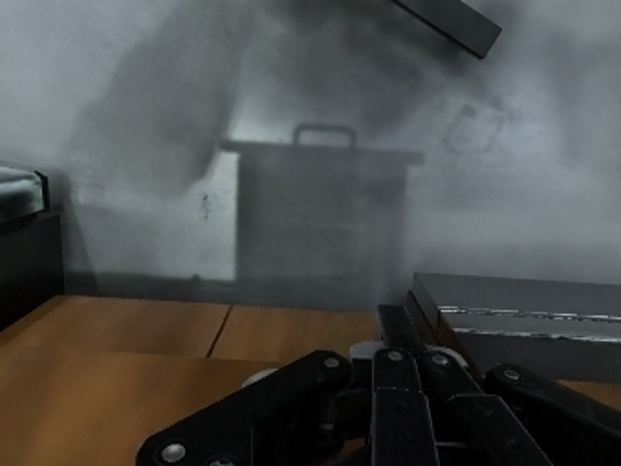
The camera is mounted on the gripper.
What's the camera depth reading for the point at (376,443)? Report lengths in meters. Just the number. 0.083
Would you say the point at (169,294) sits under 0.4 m away from the camera? Reply YES or NO. NO
From the camera, how far is the point at (519,360)? Report lengths in meters. Just the number. 0.557
Tell me the distance between the camera and the point at (552,120). Report lengths in meters. Just the number. 0.859
